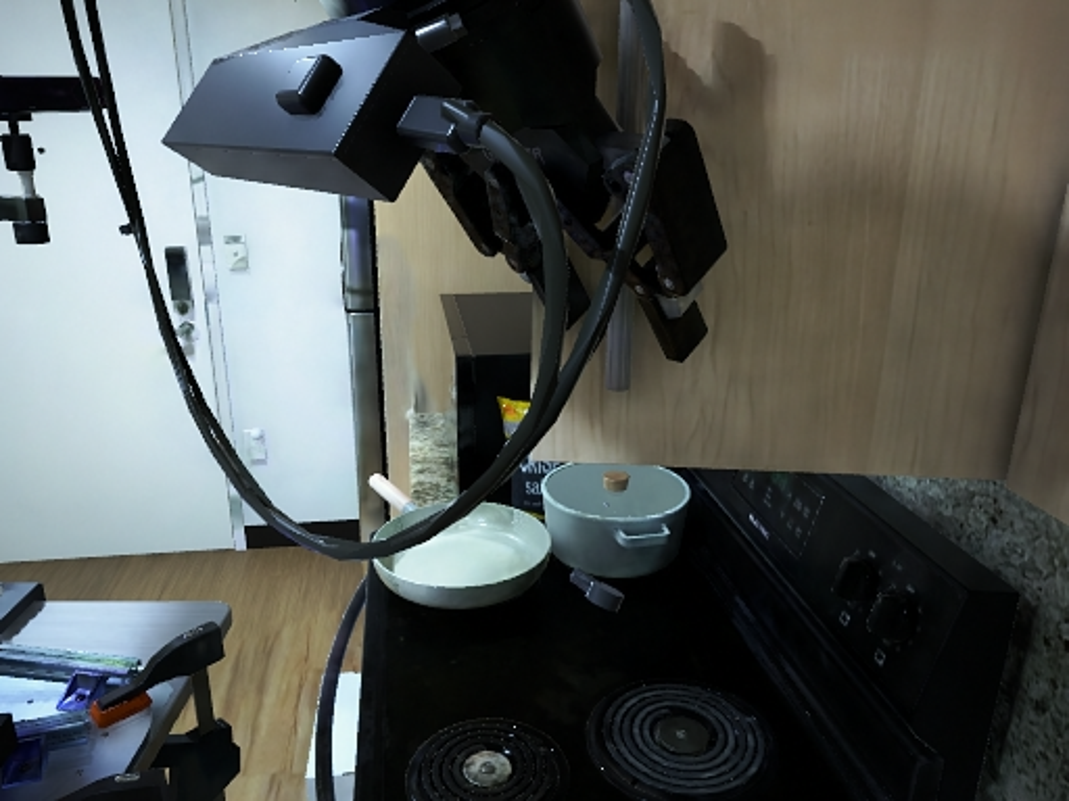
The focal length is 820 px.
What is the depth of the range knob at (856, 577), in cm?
93.2
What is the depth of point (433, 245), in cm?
214.4
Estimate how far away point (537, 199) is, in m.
0.178
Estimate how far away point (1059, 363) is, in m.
0.383
